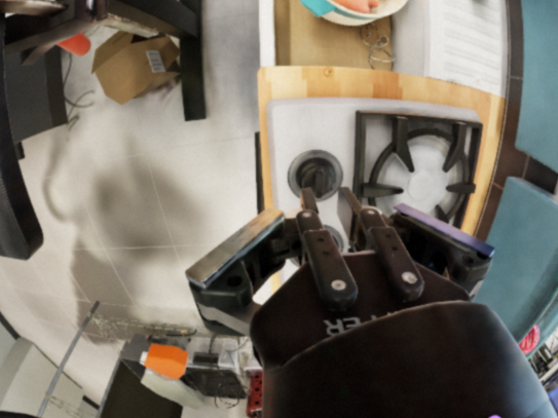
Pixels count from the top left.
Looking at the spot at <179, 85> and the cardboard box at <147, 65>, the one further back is the spot at <179, 85>.
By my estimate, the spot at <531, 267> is 14 cm from the camera.
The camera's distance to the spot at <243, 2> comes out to 58 cm.
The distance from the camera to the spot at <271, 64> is 20 cm.
